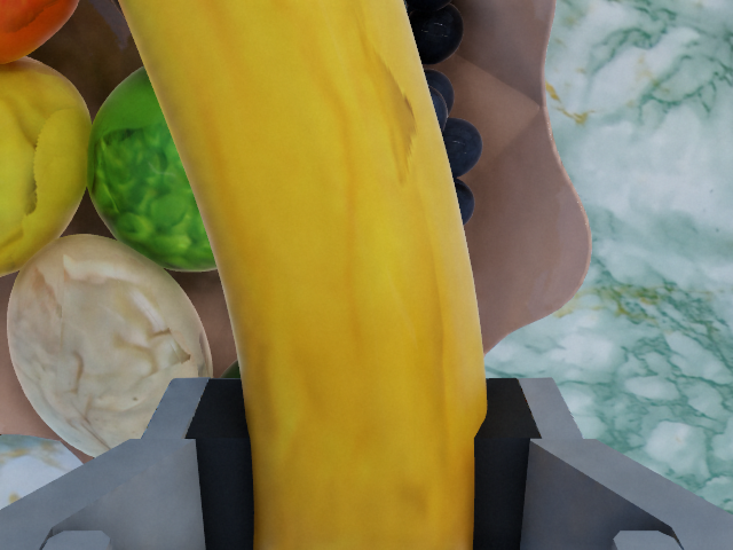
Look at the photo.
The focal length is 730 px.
Prompt: How far does the spot at (487, 130) lie from the point of view of this shot?
1: 43.4cm 2: 24.4cm
Response: 2

Prompt: How far away from the viewer does the spot at (577, 331) sit?
1: 51.5cm 2: 31.3cm 3: 84.5cm 4: 138.8cm
Response: 2

Prompt: Range to the spot at (355, 100)?
1: 11.0cm 2: 18.3cm 3: 4.0cm 4: 6.6cm
Response: 4

Prompt: Between the spot at (117, 144) and the spot at (577, 331), how far is it?
1: 14.0cm 2: 20.1cm 3: 9.8cm
Response: 2

Prompt: Distance of the spot at (406, 512) from the lens?
1: 5.5cm 2: 7.8cm 3: 3.9cm
Response: 2

Prompt: Q: distance between the spot at (355, 100) and the spot at (5, 449)?
1: 33.4cm 2: 17.7cm 3: 9.4cm 4: 5.0cm
Response: 1

